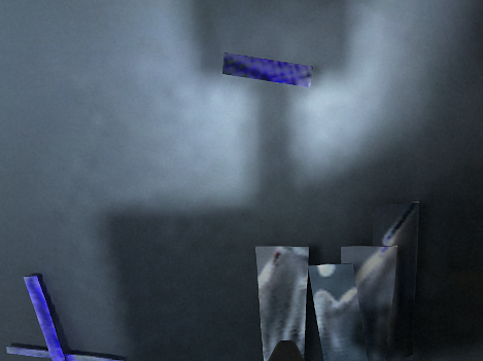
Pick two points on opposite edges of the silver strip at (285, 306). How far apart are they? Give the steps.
Physical size ≈ 1.5 cm
Endpoints: (259, 306), (305, 306)
Size in the image = 305 - 259 = 46 px
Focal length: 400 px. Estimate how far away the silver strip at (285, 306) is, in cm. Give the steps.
Distance = focal length * physical size / size in the image = 400 * 1.5 / 46 = 13.0 cm
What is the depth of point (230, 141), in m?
0.112
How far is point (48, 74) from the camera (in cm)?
10.4
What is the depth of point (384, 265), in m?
0.121
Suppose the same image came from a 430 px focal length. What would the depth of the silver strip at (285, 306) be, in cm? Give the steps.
Distance = focal length * physical size / size in the image = 430 * 1.5 / 46 = 14.0 cm
